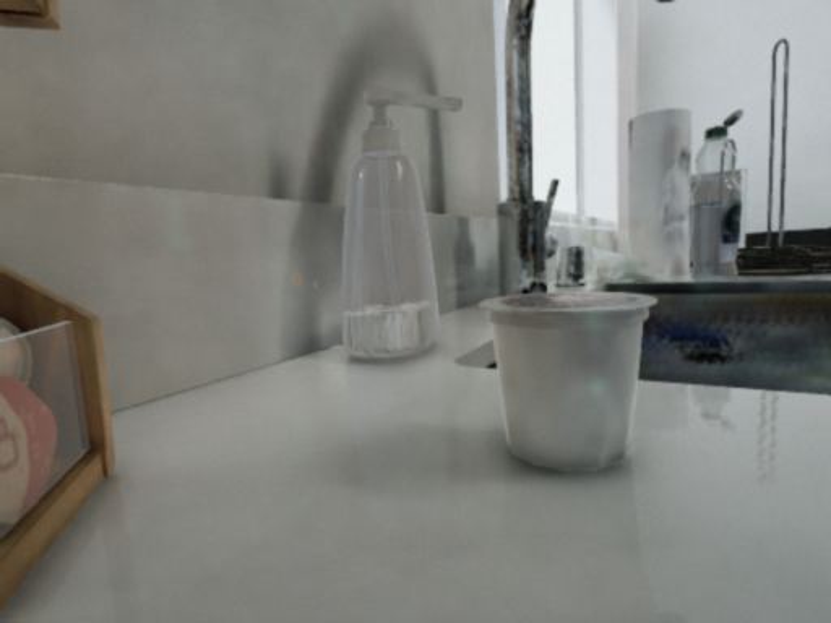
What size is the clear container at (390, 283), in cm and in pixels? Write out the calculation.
Physical size ≈ 12.9 cm
Edge pixels: (383, 358), (403, 152)
Size in pixels = √((403 - 383)² + (358 - 152)²) = 207 px
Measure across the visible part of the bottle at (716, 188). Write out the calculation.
Physical size ≈ 21.9 cm
Edge pixels: (714, 280), (719, 126)
Size in pixels = √((719 - 714)² + (280 - 126)²) = 154 px
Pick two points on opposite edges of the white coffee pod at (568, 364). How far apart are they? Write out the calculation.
Physical size ≈ 5.1 cm
Edge pixels: (568, 292), (568, 470)
Size in pixels = 470 - 292 = 178 px
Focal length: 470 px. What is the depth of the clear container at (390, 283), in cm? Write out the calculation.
Depth = focal length × physical size / size in pixels = 470 × 12.9 / 207 = 29.3 cm
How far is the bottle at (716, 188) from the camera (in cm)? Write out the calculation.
Depth = focal length × physical size / size in pixels = 470 × 21.9 / 154 = 66.8 cm
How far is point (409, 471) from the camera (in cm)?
13.9
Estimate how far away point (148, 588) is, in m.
0.09
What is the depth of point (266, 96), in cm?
31.8
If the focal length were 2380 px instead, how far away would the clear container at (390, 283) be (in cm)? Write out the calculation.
Depth = focal length × physical size / size in pixels = 2380 × 12.9 / 207 = 148.3 cm
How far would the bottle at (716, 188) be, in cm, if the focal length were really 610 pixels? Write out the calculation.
Depth = focal length × physical size / size in pixels = 610 × 21.9 / 154 = 86.7 cm
